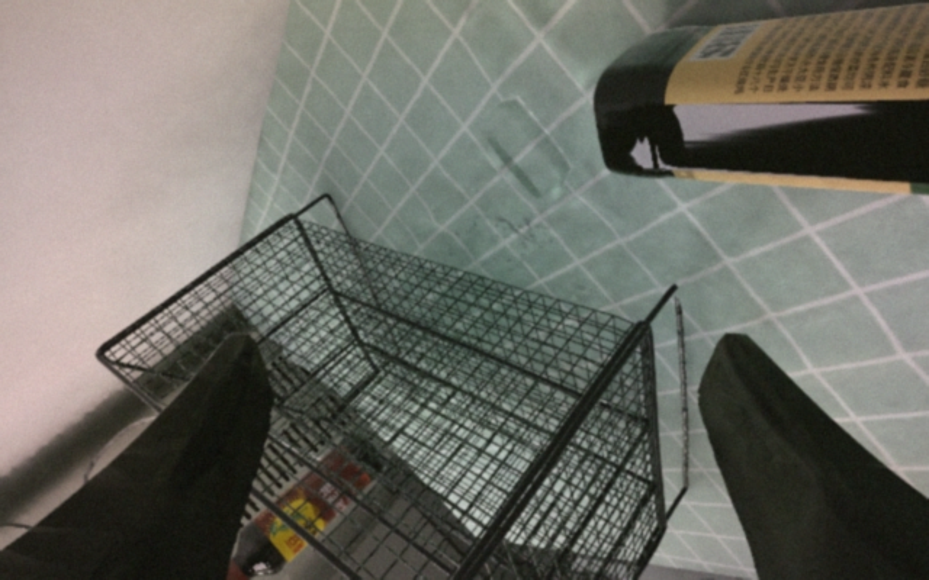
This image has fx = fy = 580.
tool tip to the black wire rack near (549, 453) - 6in
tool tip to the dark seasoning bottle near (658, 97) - 5in
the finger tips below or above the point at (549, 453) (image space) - above
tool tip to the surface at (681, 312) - 10in
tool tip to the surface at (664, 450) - 15in
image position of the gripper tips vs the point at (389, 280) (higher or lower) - lower
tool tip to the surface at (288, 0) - 15in
